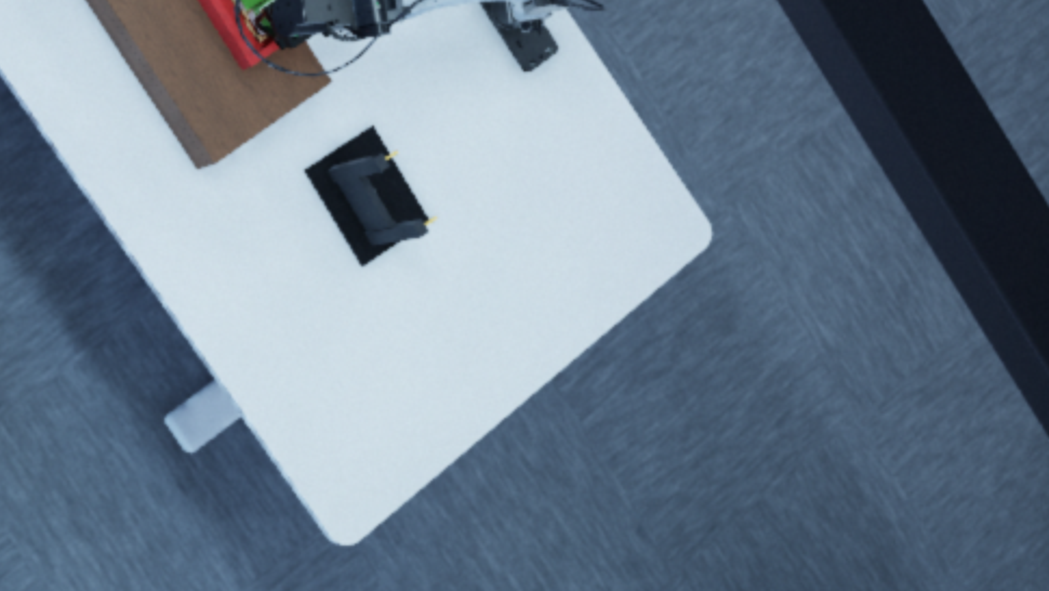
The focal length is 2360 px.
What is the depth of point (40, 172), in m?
4.13
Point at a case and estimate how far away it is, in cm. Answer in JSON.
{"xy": [152, 20], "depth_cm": 336.5}
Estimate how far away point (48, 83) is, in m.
3.39
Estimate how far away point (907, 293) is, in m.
4.75
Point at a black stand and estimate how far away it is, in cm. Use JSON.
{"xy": [366, 206], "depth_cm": 348.0}
